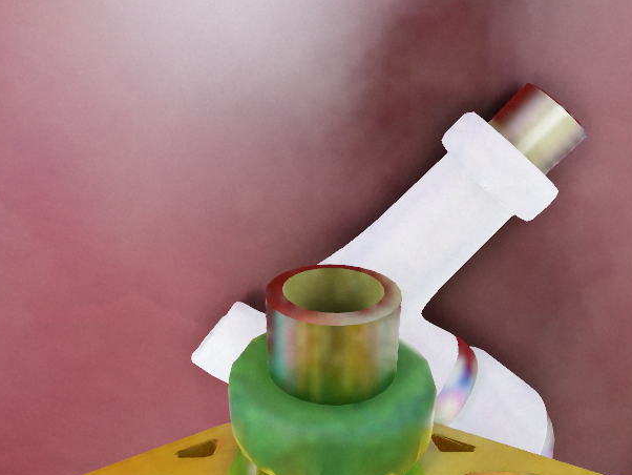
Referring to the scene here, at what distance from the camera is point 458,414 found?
122mm

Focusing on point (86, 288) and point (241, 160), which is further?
point (86, 288)

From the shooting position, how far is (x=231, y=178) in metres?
0.141

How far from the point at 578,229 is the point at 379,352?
3.71 inches

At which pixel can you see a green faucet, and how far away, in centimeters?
(327, 370), 6.3 centimeters

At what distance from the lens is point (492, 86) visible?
12.5 cm

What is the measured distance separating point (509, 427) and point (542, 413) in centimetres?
1.2

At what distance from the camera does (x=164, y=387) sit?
6.74 inches

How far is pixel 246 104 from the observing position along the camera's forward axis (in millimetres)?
133

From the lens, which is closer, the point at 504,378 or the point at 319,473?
the point at 319,473

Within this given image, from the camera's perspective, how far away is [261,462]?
0.065 m

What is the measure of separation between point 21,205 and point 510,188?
0.132 metres

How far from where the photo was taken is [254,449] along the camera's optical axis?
0.215 ft

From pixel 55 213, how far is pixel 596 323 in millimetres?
156

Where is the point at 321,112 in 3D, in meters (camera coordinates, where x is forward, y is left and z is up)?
(0.132, -0.001, 0.031)

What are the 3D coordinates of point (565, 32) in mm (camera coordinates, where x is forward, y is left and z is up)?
(119, -56, 46)

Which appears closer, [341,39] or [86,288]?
[341,39]

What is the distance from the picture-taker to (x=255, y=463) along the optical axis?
0.218ft
